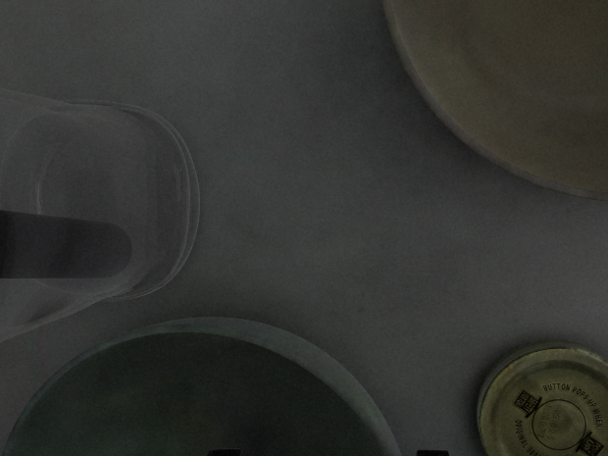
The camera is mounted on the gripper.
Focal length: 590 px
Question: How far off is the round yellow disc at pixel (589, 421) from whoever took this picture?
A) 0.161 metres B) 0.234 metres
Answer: B)

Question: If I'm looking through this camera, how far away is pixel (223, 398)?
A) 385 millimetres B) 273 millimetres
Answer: B)

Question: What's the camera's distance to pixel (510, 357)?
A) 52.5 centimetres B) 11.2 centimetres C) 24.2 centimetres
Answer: C)

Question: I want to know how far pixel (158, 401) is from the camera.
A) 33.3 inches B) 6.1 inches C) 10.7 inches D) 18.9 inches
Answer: C)

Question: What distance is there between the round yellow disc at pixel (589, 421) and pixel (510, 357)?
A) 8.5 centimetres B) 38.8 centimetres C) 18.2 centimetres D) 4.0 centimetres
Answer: D)

